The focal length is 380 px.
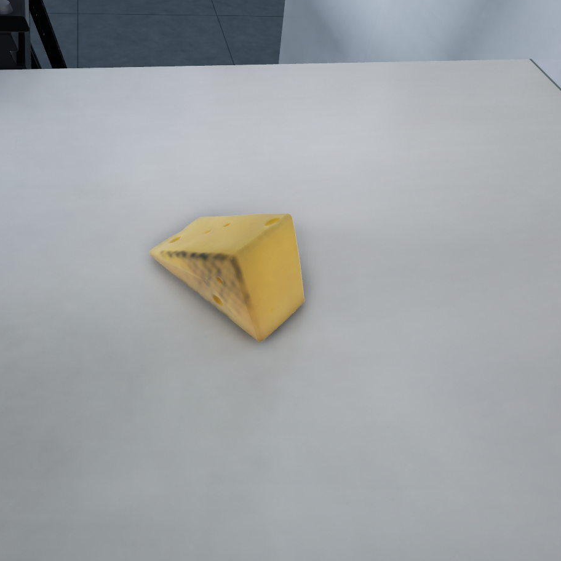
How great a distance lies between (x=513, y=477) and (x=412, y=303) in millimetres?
83

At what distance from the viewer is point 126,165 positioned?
0.712ft

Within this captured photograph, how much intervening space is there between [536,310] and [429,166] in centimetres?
11.0

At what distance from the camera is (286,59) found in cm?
104.4

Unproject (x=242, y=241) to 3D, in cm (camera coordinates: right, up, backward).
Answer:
(-1.4, 1.5, -14.5)

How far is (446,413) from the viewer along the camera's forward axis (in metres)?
0.16

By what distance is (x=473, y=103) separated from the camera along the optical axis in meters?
0.29

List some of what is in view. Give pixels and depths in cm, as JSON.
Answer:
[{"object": "yellow wedge", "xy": [258, 282], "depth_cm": 15.1}]

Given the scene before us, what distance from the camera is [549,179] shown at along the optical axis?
0.26 meters

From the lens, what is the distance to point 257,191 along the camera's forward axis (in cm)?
21.8

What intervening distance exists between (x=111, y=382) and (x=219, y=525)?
6.7 cm

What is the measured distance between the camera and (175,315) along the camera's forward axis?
17.4 cm

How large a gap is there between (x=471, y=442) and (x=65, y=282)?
191 mm

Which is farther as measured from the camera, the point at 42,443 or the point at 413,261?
the point at 413,261

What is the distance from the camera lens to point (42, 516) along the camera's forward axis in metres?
0.13

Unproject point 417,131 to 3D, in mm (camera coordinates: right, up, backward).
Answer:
(98, 106, -266)

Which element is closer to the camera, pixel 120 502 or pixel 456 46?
pixel 120 502

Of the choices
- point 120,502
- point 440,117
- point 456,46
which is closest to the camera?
point 120,502
